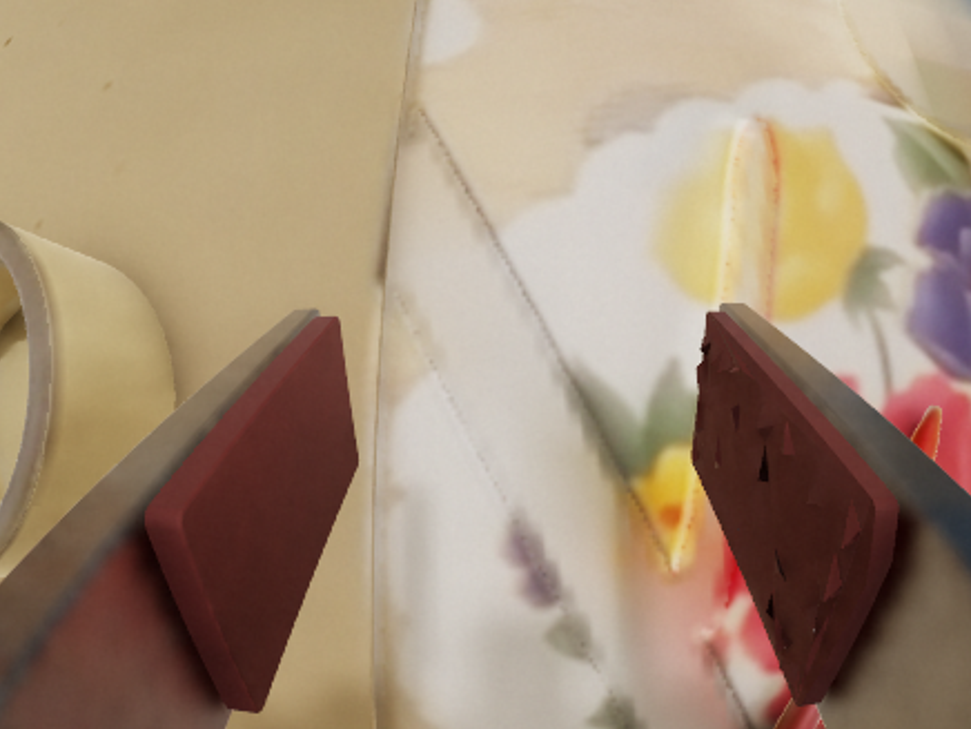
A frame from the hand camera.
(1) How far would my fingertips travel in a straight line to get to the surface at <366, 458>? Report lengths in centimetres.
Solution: 8.4 centimetres
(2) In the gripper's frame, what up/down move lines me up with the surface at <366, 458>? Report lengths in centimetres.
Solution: down: 4.5 centimetres
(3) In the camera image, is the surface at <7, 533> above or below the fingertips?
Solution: below
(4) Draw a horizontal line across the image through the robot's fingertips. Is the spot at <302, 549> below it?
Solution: yes
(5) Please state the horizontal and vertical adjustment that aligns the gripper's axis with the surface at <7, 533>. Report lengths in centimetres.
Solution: left: 10.8 centimetres, then down: 3.5 centimetres
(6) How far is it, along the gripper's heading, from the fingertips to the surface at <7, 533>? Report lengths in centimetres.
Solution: 0.5 centimetres
